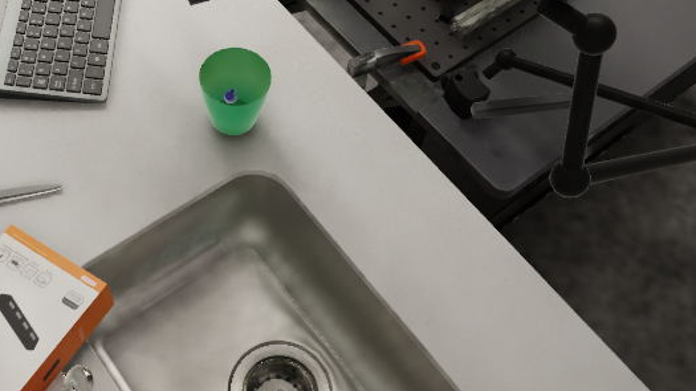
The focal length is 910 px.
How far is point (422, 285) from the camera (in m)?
0.925
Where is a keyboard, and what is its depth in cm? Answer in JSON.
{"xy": [43, 3], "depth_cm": 109.3}
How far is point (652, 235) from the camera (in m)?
1.937
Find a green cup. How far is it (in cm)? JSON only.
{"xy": [224, 69], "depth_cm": 101.1}
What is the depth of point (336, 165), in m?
1.002
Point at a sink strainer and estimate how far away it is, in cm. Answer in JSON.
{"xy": [285, 382], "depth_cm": 105.0}
